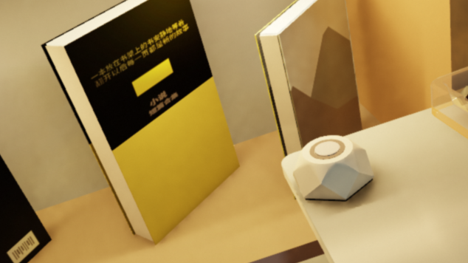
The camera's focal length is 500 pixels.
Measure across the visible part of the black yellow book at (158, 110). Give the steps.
Real size ≈ 26.2 cm
Edges: (109, 8), (202, 200)
Size in pixels = √((202 − 109)² + (200 − 8)²) = 213 px
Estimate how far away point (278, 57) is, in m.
0.49
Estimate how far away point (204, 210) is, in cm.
63.6
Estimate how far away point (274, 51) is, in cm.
49.2
